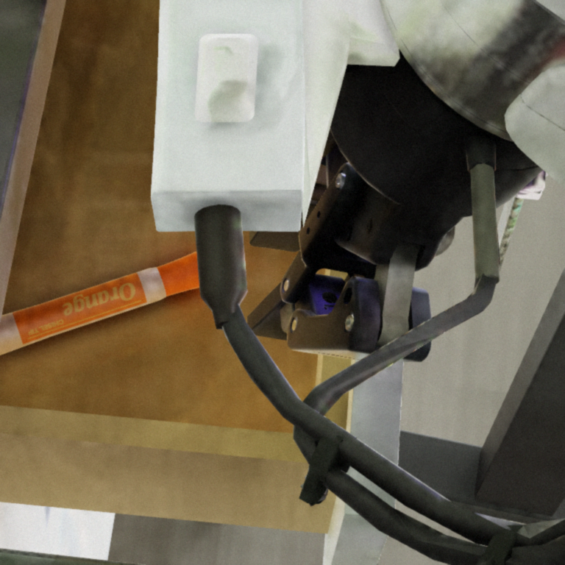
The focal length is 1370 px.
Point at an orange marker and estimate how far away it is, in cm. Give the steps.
Location: (118, 293)
Edges: (72, 293), (83, 325)
Size in pixels = √((83 - 72)² + (325 - 293)²) = 34 px
Real size ≈ 1.6 cm
Distance = focal length × real size / size in pixels = 1370 × 1.6 / 34 = 64.5 cm
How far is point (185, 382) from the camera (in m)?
0.672
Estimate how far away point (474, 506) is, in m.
1.279
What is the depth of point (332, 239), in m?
0.466
